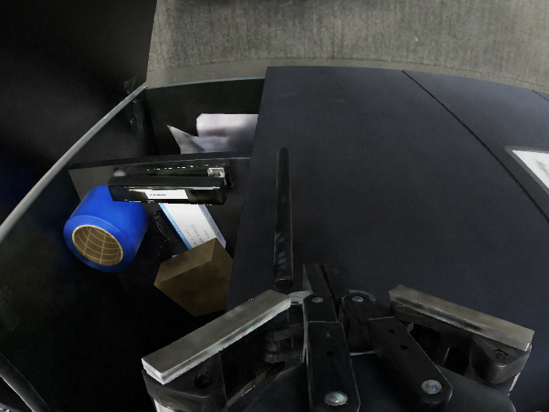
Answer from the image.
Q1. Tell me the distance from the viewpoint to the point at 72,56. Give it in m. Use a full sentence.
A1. The point at 72,56 lies at roughly 0.366 m from the camera.

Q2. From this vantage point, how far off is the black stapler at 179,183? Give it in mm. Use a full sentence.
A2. The distance between the lens and the black stapler at 179,183 is 383 mm.

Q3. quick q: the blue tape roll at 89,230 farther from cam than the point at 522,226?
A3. Yes

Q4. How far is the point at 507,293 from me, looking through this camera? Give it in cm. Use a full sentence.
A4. From the viewpoint of this photo, the point at 507,293 is 19.5 cm away.

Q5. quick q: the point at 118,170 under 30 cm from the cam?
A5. No

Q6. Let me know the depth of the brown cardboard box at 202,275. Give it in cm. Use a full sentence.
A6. The z-distance from the camera to the brown cardboard box at 202,275 is 45.2 cm.

